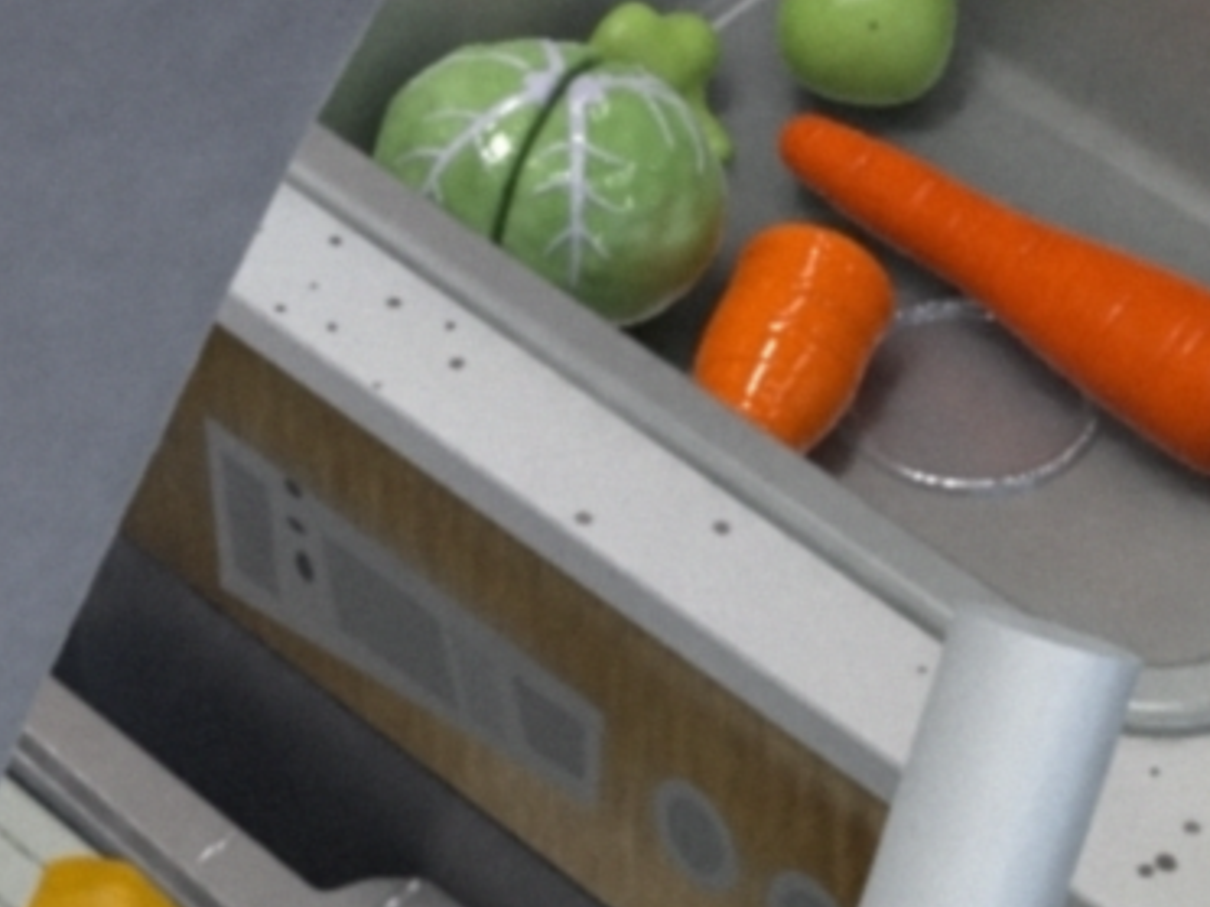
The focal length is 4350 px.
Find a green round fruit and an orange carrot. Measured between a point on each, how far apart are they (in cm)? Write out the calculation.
Green round fruit: at (834, 14), depth ≈ 85.8 cm
Orange carrot: at (1201, 407), depth ≈ 78.4 cm
Difference across the image ≈ 9.6 cm
Depth difference = 85.8 - 78.4 = 7.4 cm
Distance = √(difference across the image² + depth difference²) = √(9.6² + 7.4²) = 12.1 cm
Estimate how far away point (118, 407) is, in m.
0.404
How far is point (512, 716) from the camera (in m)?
0.780
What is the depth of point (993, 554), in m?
0.796
